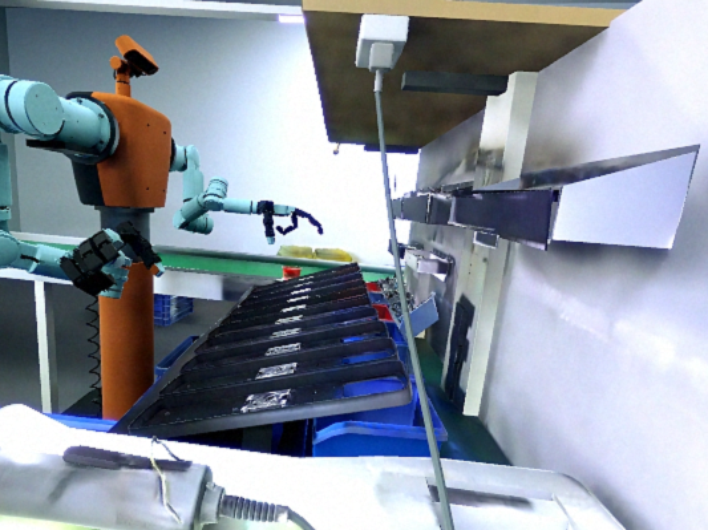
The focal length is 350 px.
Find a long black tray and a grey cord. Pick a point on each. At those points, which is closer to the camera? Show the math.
Long black tray: pixel (384, 344), depth: about 51.4 cm
Grey cord: pixel (408, 328), depth: about 31.3 cm
Depths: 31.3 < 51.4
Answer: grey cord
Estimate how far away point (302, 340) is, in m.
0.607
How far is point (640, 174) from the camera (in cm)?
26.6
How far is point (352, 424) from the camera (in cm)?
38.0
